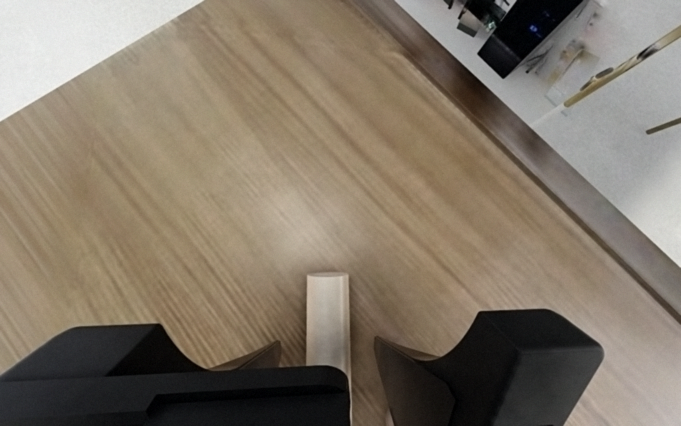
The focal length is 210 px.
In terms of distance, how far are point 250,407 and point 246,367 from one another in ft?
0.226

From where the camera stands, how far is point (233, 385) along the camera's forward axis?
0.033 metres

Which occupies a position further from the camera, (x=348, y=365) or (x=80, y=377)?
(x=348, y=365)

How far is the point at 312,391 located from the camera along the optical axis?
0.033m

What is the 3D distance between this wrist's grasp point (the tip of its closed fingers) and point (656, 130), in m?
1.881

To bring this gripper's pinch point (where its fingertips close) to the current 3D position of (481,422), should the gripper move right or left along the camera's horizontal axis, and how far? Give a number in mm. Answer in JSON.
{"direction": "right", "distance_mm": 42}

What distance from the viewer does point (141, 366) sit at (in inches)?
1.60

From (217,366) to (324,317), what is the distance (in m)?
0.060

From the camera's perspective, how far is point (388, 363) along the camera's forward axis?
0.112 meters

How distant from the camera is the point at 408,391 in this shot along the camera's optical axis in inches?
3.47

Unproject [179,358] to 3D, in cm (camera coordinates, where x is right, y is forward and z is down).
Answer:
(-3.9, 5.0, 3.5)

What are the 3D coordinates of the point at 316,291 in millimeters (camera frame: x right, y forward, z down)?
(-15, 132, 50)

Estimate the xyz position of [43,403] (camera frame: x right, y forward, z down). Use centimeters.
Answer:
(-4.3, 3.0, 2.7)

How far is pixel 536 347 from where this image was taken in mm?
41

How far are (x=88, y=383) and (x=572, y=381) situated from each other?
90 millimetres

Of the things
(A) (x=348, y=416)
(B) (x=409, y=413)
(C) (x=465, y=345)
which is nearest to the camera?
(A) (x=348, y=416)

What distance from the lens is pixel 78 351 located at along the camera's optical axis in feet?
0.126

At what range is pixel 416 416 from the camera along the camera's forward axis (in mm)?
81

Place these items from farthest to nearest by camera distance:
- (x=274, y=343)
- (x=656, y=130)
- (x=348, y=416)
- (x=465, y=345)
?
(x=656, y=130) > (x=274, y=343) > (x=465, y=345) > (x=348, y=416)

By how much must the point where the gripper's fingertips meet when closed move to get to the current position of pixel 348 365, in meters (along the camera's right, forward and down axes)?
(0.014, -0.011, 0.007)

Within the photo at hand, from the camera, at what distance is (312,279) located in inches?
5.35

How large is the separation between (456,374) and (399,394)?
5.7 centimetres

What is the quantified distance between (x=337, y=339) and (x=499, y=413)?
9.5 cm

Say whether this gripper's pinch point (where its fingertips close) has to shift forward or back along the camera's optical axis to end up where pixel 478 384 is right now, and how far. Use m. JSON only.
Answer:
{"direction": "back", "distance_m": 0.092}

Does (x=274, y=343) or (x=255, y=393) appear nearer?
(x=255, y=393)

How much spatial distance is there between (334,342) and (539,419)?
0.098 m
